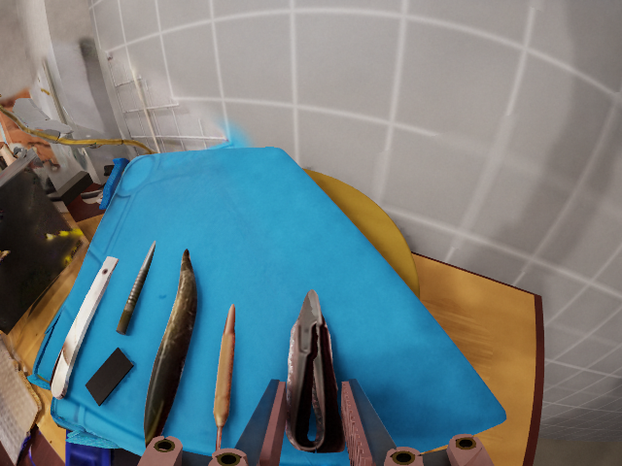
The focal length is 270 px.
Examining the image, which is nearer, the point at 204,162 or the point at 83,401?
the point at 83,401

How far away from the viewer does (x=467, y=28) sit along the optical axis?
0.143m

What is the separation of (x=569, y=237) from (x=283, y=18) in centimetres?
36.3

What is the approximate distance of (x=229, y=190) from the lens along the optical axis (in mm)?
216

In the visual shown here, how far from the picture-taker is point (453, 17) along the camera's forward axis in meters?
0.142

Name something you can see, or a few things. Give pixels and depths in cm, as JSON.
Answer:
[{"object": "dark curved tapered handle", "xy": [166, 360], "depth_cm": 12.6}, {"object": "thread snips", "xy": [304, 379], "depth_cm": 12.0}, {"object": "flat black rectangular block", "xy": [116, 360], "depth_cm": 13.1}]

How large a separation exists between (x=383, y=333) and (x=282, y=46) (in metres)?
0.258

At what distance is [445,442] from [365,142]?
253 millimetres

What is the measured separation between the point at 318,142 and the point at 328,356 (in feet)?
0.716

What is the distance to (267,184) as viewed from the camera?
0.701 ft

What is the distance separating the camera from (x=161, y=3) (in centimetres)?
21.9

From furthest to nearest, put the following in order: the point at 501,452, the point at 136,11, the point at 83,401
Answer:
the point at 136,11
the point at 501,452
the point at 83,401

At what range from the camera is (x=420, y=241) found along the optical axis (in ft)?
0.998

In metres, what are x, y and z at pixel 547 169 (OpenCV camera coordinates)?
(0.214, -0.058, 0.177)

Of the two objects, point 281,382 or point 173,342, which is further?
point 173,342

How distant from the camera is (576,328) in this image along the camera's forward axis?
254mm

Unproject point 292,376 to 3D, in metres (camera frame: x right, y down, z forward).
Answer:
(-0.009, 0.070, 0.121)

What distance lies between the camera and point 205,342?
0.145 meters
